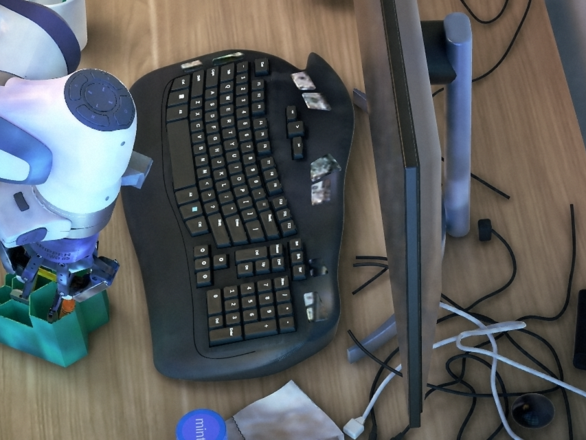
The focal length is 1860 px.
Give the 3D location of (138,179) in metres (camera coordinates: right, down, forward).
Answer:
(-0.159, -0.042, 1.913)

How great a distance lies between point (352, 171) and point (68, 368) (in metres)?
0.43

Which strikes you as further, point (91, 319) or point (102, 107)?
point (91, 319)

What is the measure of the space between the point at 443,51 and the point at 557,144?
0.36 meters

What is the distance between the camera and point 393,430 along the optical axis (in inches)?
80.95

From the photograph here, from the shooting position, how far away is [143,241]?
7.290ft

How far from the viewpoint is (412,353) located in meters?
1.84

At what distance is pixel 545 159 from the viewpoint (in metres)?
2.29

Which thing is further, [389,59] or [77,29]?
[77,29]

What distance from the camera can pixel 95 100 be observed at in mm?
1727

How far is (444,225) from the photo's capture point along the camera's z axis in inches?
86.59

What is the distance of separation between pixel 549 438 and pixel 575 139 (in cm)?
43.7

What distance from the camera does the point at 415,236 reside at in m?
1.70

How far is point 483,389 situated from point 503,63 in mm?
502

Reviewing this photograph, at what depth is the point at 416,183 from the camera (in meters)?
1.64

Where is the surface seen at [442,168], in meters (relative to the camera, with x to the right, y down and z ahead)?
(0.183, -0.063, 2.288)

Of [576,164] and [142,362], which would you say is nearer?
[142,362]
